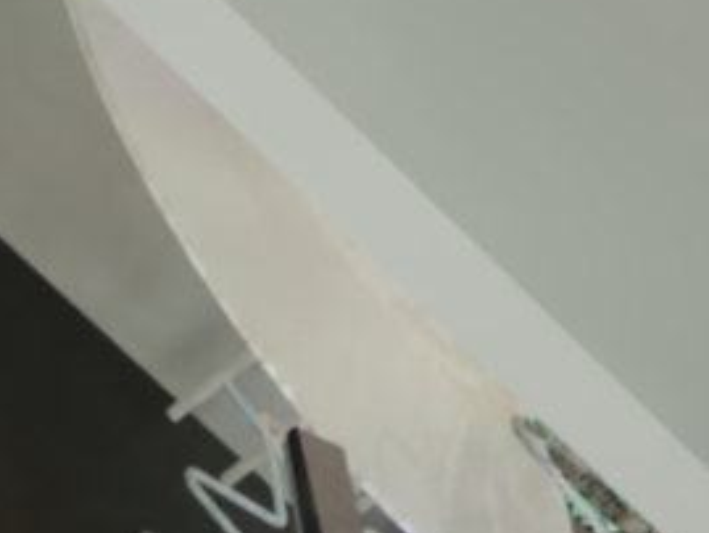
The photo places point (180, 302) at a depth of 2.2 m.
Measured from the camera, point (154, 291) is 2.2 m away.
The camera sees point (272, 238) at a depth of 1.9 m.
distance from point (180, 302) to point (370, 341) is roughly 0.3 m
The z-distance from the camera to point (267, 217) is 1.9 m.
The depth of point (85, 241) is 2.2 m.
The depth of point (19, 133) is 2.2 m.
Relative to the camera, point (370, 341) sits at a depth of 1.9 m.
